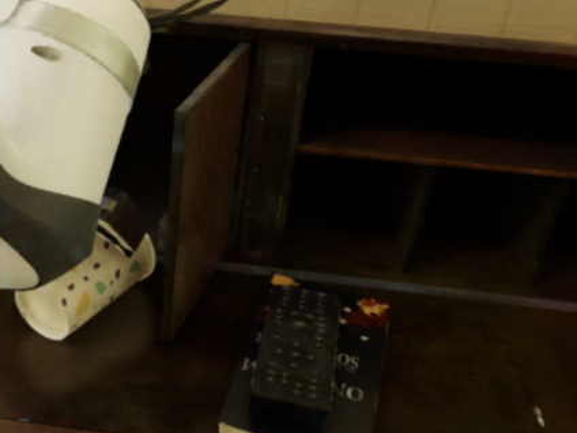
[request] At what distance from the camera does point column 344, row 307 appear? Use meters.
[reply] The depth is 0.721 m.
[request] Can you tell if point column 574, row 4 is closer to the camera than the remote control near column 287, row 377? (Y/N)
[reply] N.
[request] So how far away from us is the wooden cabinet door near column 203, row 180 in this picture? Use meters.
[reply] I'd estimate 0.650 m.
[request] Which one's nearer, point column 404, row 109 or point column 187, row 273?
[reply] Point column 187, row 273, it seems.
[request] What depth would a depth sensor at the camera report for point column 357, row 22? Use meters.
[reply] Point column 357, row 22 sits about 0.679 m away.
[request] Guess how far point column 378, row 354 is from the lens. Use meters.
[reply] I'd estimate 0.677 m.
[request] More than 0.8 m between the camera and point column 74, row 63? (Y/N)
[reply] N.
